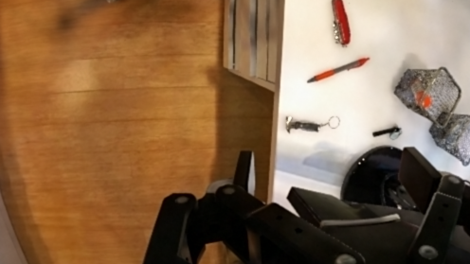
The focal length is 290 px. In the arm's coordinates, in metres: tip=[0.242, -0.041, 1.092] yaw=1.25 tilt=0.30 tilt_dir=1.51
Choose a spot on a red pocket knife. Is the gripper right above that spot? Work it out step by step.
Red pocket knife: pixel (338, 18)
Where the gripper would land: (203, 63)
Gap right in the picture ≈ 0.196 m
Gap up in the picture ≈ 0.113 m
Picture right, in the arm's axes = (cos(yaw), sin(yaw)) = (cos(1.25), sin(1.25)) = (0.315, 0.949)
Picture up, in the arm's axes = (-sin(yaw), cos(yaw)) = (-0.949, 0.315)
Move = gap right × picture right + gap up × picture up = 0.196 × (0.315, 0.949) + 0.113 × (-0.949, 0.315) = (-0.045, 0.222) m
Target = tip + move = (0.242, -0.041) + (-0.045, 0.222) = (0.197, 0.181) m
Length of the move = √((-0.045)² + 0.222²) = 0.227 m
Lined up (within 0.02 m)? 0.227 ≥ 0.02, so no
